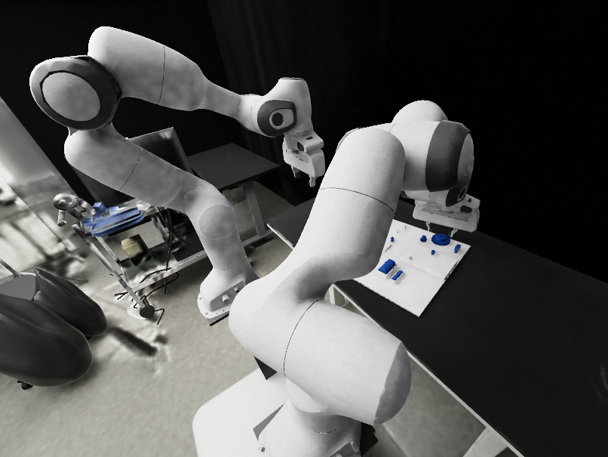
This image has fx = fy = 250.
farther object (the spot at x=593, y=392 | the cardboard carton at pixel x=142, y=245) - The cardboard carton at pixel x=142, y=245
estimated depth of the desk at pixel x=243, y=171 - 221.3 centimetres
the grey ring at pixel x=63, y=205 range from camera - 145.5 centimetres
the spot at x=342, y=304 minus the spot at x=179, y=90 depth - 116.7 centimetres
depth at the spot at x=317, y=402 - 28.3 centimetres
